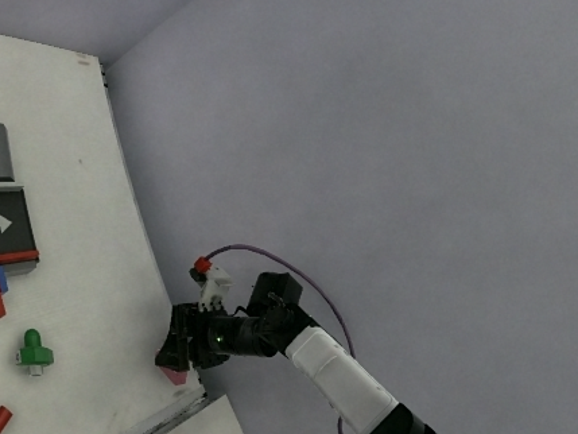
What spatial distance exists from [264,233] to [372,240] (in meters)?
0.187

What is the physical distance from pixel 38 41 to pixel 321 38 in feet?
1.739

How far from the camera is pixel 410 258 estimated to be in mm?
636

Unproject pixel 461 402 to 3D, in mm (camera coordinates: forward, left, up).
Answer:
(607, -263, -287)

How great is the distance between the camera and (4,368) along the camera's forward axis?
18.73 inches

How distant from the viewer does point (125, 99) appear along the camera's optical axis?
2.906 feet

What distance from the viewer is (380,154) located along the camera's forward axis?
2.129 ft

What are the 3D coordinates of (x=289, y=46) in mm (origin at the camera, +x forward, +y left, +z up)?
(709, 4, 286)

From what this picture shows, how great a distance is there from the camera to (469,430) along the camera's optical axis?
602 millimetres

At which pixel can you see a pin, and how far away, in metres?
[0, 421], 0.422 metres

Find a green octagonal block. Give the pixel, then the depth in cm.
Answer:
[33,353], 47.8 cm

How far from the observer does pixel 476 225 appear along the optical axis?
1.936 ft

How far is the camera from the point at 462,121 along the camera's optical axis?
0.591 m

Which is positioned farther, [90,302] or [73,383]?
[90,302]

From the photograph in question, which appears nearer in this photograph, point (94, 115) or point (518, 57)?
point (518, 57)

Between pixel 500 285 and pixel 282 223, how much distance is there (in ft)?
1.172

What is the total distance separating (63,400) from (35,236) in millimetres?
243

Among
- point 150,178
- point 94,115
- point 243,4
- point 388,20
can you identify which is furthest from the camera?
point 150,178

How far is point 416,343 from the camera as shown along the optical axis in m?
0.637
